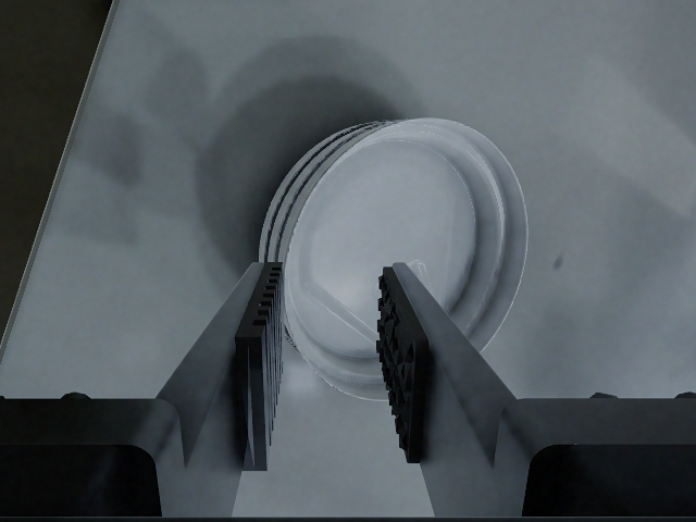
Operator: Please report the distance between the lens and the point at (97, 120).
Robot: The point at (97, 120) sits about 12.6 centimeters away.
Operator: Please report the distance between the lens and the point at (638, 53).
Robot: The point at (638, 53) sits about 22.4 centimeters away.
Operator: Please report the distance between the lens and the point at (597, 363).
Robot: The point at (597, 363) sits about 27.5 centimeters away.
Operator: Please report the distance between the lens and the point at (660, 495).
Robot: The point at (660, 495) sits about 3.1 centimeters away.
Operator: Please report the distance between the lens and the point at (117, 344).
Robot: The point at (117, 344) sits about 14.4 centimeters away.
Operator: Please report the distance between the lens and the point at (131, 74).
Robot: The point at (131, 74) sits about 12.7 centimeters away.
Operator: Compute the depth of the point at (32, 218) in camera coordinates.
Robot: Depth: 98.1 centimeters.
